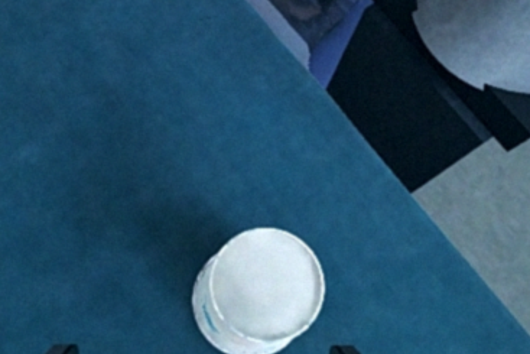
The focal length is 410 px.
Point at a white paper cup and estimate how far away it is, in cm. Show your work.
Location: (231, 307)
Edges: (219, 251), (296, 334)
Size in pixels = √((296 − 219)² + (334 − 251)²) = 113 px
Physical size ≈ 5.1 cm
Depth = focal length × physical size ÷ size in pixels = 410 × 5.1 ÷ 113 = 18.5 cm
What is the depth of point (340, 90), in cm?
41.9
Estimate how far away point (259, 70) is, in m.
0.310
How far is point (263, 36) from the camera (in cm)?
31.7
